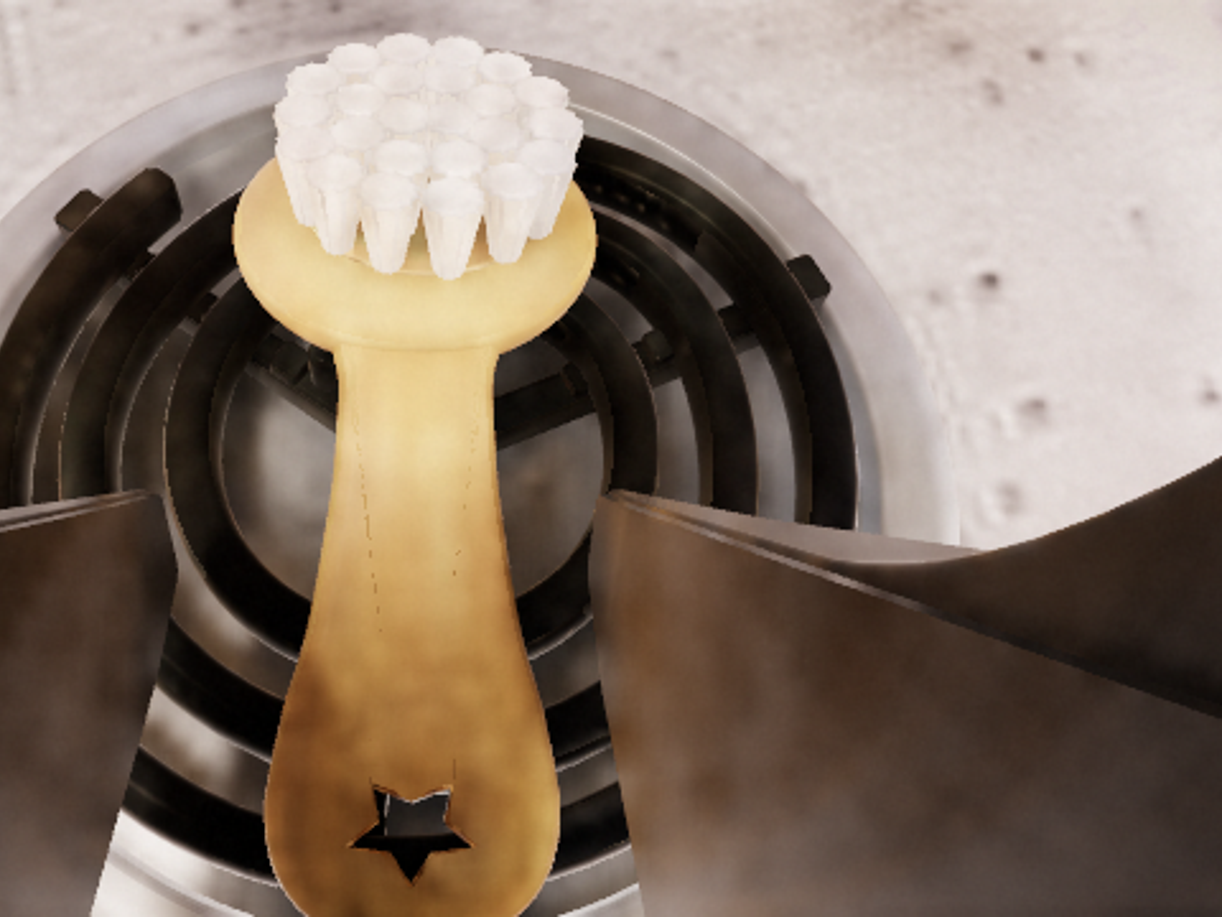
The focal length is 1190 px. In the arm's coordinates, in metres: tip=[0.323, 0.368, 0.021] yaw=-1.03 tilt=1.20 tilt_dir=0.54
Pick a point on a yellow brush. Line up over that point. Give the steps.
Yellow brush: at (449, 227)
Spot straight below the gripper: (383, 542)
Offset right in the image ≈ 0.007 m
Offset up in the image ≈ 0.026 m
Image right, in the arm's axes = (cos(yaw), sin(yaw)) = (cos(-1.03), sin(-1.03)) = (0.515, -0.857)
Image up, in the arm's axes = (-sin(yaw), cos(yaw)) = (0.857, 0.515)
Move = offset right * image right + offset up * image up = 0.007 * (0.515, -0.857) + 0.026 * (0.857, 0.515) = (0.026, 0.007) m
Goal = tip + move = (0.323, 0.368) + (0.026, 0.007) = (0.349, 0.375) m
Length of the move = sqrt(0.026^2 + 0.007^2) = 0.027 m
Lined up to begin with (within 0.02 m)? 0.027 >= 0.02, so no
